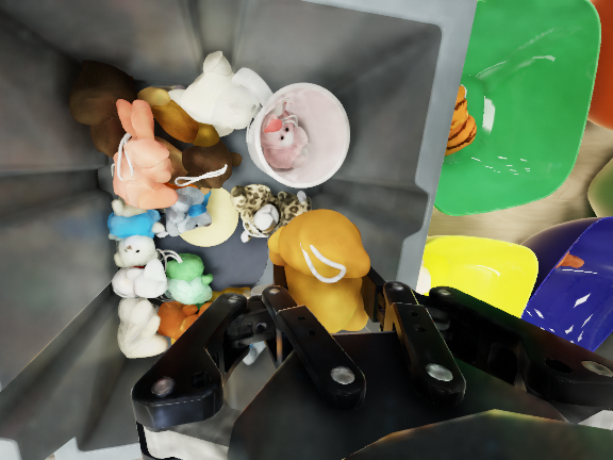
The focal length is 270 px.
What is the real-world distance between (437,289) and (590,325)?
52.9cm

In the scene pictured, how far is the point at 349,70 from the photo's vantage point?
0.701 feet

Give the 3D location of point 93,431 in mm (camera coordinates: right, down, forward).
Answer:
(-193, 181, 215)

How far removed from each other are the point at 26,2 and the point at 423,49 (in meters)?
0.213

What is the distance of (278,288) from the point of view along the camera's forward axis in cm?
12.4

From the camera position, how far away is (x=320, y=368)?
0.072m

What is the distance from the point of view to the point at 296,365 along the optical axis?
0.082 m

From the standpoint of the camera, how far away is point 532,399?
0.077 meters

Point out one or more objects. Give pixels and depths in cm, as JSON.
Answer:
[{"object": "coral plush rabbit", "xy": [141, 185], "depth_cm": 18.5}, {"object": "plush bear", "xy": [129, 236], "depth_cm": 23.8}, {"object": "white plush animal", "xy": [135, 279], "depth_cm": 24.8}]

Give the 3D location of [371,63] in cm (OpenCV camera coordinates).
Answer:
(4.4, -12.0, 20.0)

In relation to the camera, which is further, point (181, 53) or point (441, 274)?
point (441, 274)

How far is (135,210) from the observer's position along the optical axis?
234 mm

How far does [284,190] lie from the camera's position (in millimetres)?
307

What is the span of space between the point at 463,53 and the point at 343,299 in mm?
150

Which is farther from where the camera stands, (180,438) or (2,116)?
(2,116)

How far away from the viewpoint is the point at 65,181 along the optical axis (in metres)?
0.193

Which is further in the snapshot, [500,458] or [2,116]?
[2,116]

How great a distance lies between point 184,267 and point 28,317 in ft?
0.432
